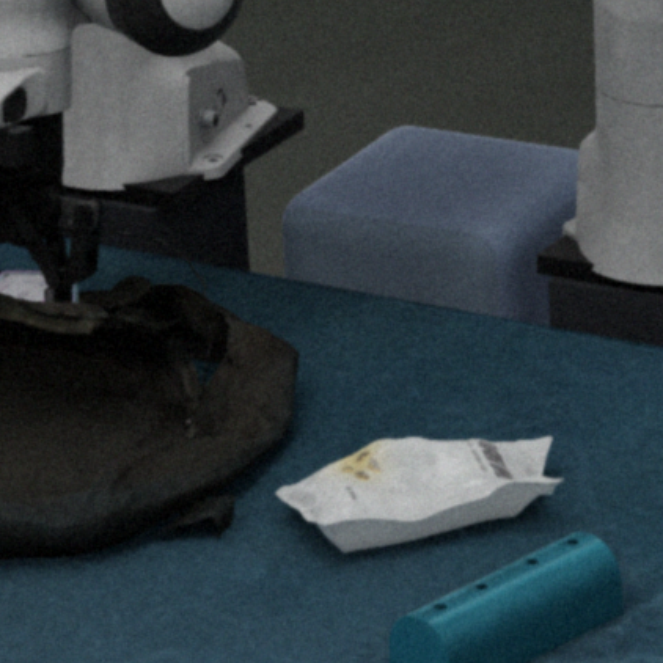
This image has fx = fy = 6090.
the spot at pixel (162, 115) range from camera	487 cm.
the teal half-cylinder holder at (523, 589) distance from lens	405 cm.
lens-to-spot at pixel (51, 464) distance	431 cm.
